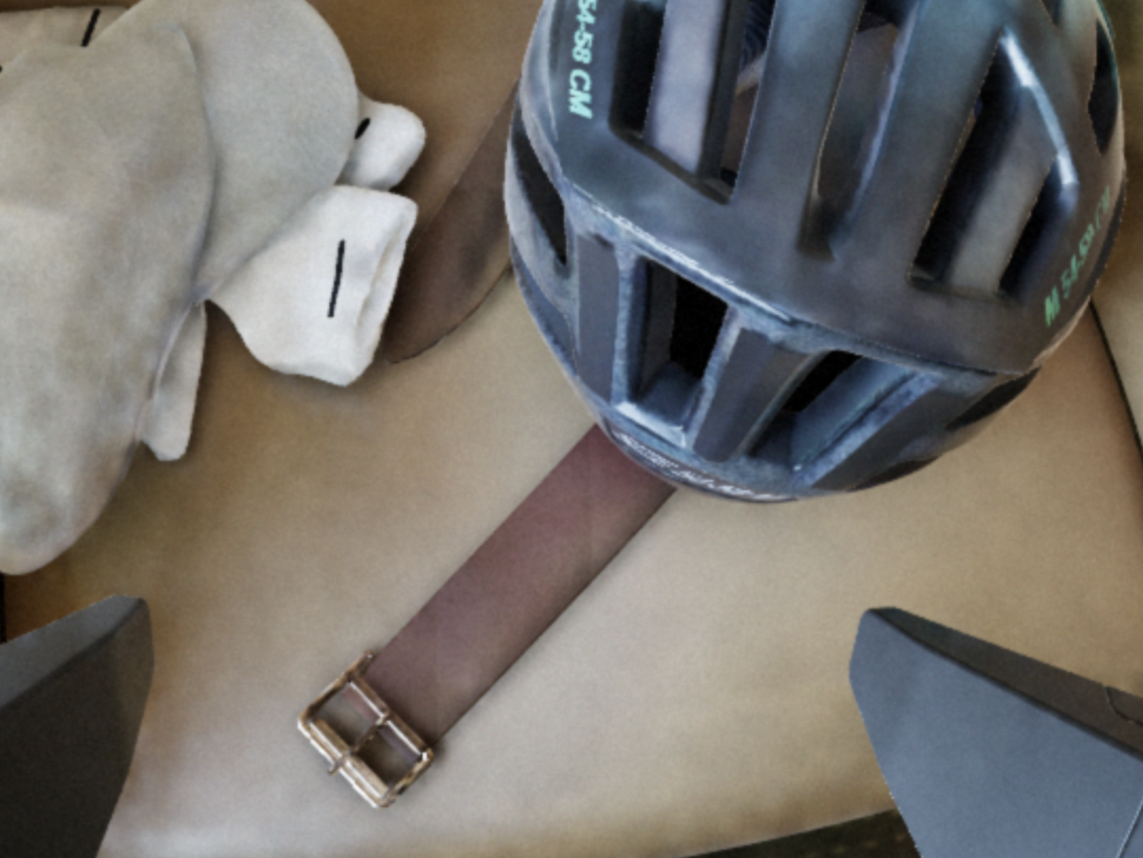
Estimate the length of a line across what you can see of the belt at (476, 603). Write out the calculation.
True size ≈ 4.1 cm
Endpoints: (450, 576), (524, 652)
Apparent size = √((524 − 450)² + (652 − 576)²) = 106 px
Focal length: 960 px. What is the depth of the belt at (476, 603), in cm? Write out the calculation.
Distance = focal length × true size / apparent size = 960 × 4.1 / 106 = 37.1 cm
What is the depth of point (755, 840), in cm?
34.9
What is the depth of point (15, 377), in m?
0.324
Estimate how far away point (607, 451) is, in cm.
36.6
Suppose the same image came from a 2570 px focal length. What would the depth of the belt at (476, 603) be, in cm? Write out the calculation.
Distance = focal length × true size / apparent size = 2570 × 4.1 / 106 = 99.4 cm
